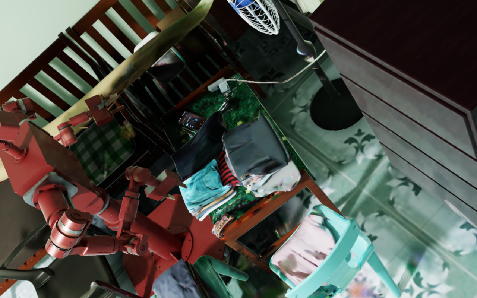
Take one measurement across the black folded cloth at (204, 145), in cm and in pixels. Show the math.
Actual size ≈ 32.0 cm
Opposite edges: (177, 173), (223, 126)
Size in pixels = √((223 - 177)² + (173 - 126)²) = 66 px
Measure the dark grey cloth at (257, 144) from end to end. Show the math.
Actual size ≈ 23.8 cm
Opposite edges: (229, 160), (276, 135)
Size in pixels = √((276 - 229)² + (160 - 135)²) = 53 px
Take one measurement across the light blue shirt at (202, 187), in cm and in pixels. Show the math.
Actual size ≈ 20.7 cm
Opposite edges: (183, 200), (220, 176)
Size in pixels = √((220 - 183)² + (200 - 176)²) = 44 px
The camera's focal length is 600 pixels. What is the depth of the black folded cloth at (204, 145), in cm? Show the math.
Depth = focal length × actual size / size in pixels = 600 × 32.0 / 66 = 290.9 cm
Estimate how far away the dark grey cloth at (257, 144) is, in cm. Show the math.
Depth = focal length × actual size / size in pixels = 600 × 23.8 / 53 = 269.4 cm
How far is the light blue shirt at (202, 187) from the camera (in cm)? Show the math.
Depth = focal length × actual size / size in pixels = 600 × 20.7 / 44 = 282.3 cm
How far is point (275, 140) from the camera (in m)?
2.575
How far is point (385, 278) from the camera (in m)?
2.598
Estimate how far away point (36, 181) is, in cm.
221.8
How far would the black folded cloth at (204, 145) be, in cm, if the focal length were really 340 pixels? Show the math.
Depth = focal length × actual size / size in pixels = 340 × 32.0 / 66 = 164.8 cm
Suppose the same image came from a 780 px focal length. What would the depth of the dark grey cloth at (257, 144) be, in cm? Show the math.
Depth = focal length × actual size / size in pixels = 780 × 23.8 / 53 = 350.3 cm
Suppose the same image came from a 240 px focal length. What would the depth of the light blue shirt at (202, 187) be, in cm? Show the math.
Depth = focal length × actual size / size in pixels = 240 × 20.7 / 44 = 112.9 cm
